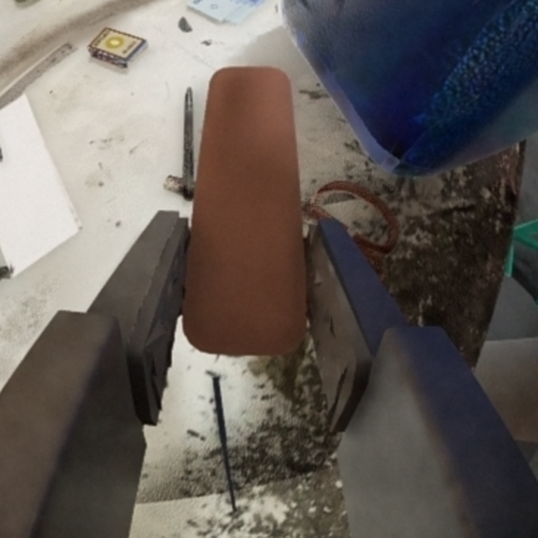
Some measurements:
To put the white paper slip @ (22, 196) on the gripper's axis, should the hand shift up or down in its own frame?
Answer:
down
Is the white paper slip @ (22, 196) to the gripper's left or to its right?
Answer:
left
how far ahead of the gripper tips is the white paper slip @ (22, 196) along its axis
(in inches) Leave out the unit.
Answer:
8.2
